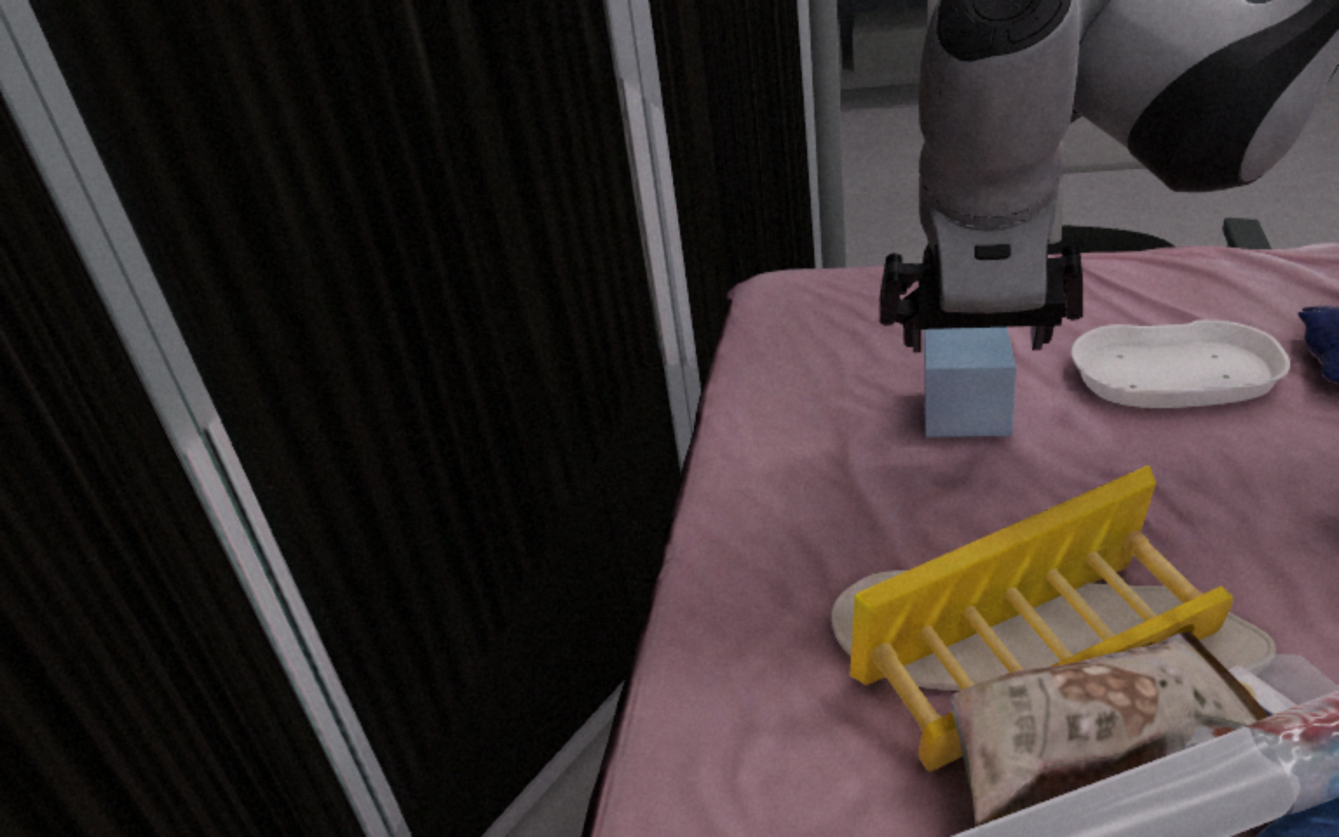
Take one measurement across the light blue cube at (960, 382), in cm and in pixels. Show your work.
Actual size ≈ 7.1 cm
Edges: (924, 382), (1014, 382)
Apparent size = 1014 - 924 = 90 px
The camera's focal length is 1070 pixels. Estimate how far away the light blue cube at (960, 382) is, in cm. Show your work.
Depth = focal length * actual size / apparent size = 1070 * 7.1 / 90 = 84.4 cm
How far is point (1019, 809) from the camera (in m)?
0.583
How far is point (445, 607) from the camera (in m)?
1.291
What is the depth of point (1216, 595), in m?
0.663
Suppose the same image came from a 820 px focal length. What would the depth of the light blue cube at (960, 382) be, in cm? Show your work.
Depth = focal length * actual size / apparent size = 820 * 7.1 / 90 = 64.7 cm
